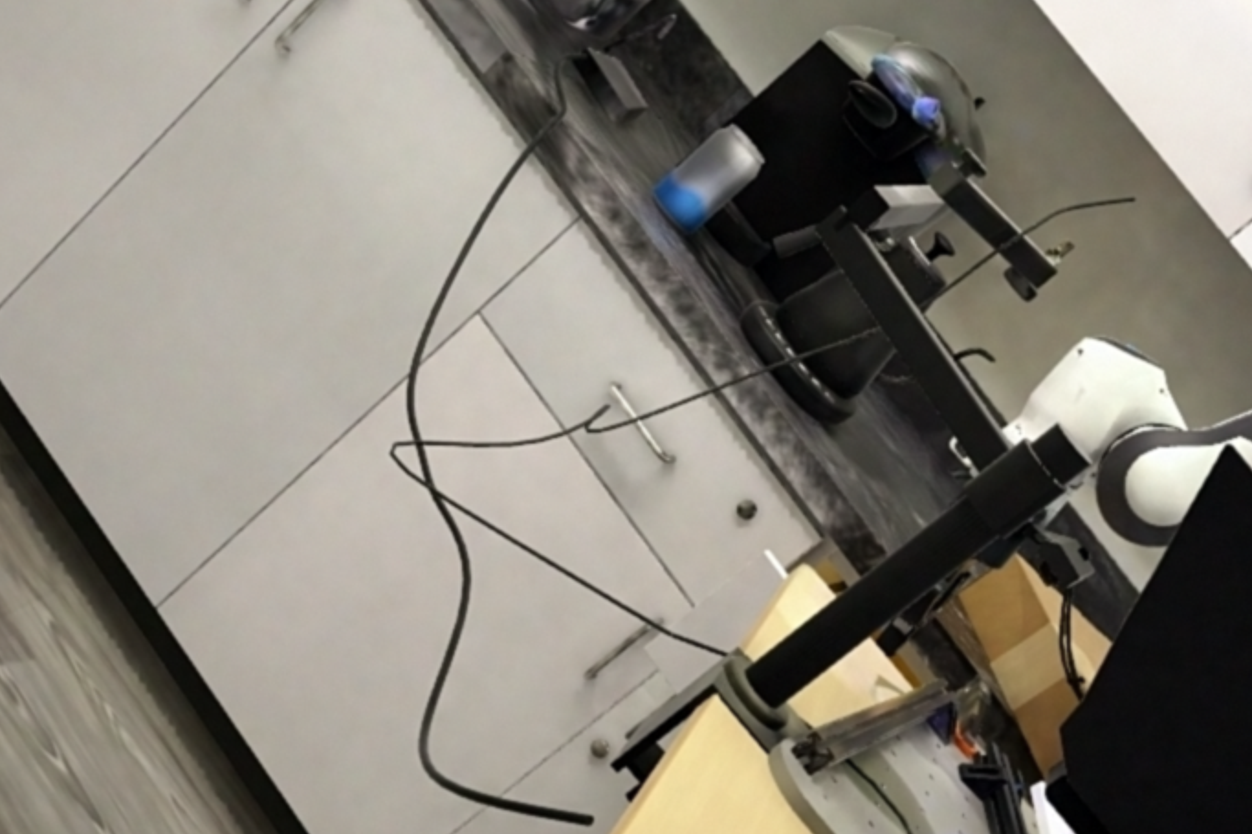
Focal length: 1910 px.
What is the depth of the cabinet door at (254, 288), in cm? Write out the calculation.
Physical size ≈ 71.9 cm
Edges: (69, 483), (470, 62)
Size in pixels = √((470 − 69)² + (483 − 62)²) = 581 px
Depth = focal length × physical size / size in pixels = 1910 × 71.9 / 581 = 236.4 cm
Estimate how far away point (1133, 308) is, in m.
2.466
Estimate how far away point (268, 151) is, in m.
2.209
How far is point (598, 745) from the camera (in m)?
2.123
